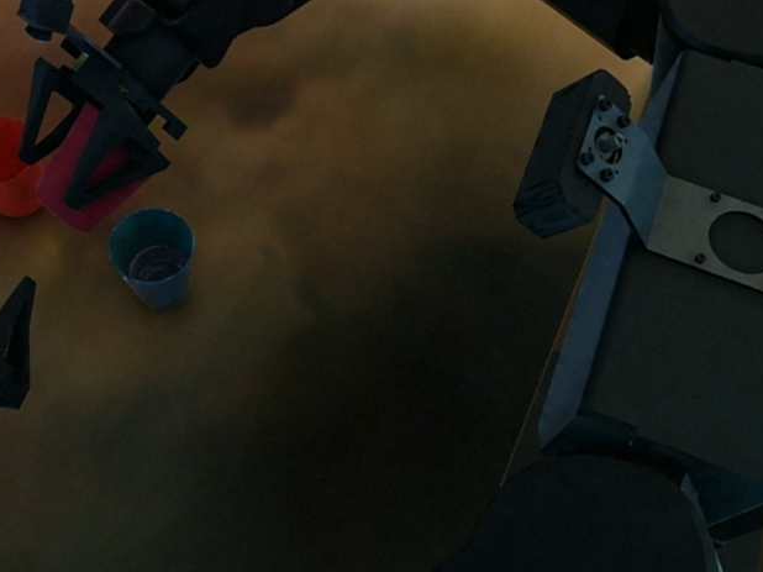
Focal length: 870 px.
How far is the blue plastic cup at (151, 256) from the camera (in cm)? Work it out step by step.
Real span ~ 9.4 cm
Edges: (151, 208), (151, 306)
Apparent span = 306 - 208 = 98 px
Distance from the camera = focal length * real span / apparent span = 870 * 9.4 / 98 = 83.4 cm
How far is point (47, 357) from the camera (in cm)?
81.6
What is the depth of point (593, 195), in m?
0.449
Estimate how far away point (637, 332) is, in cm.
45.9
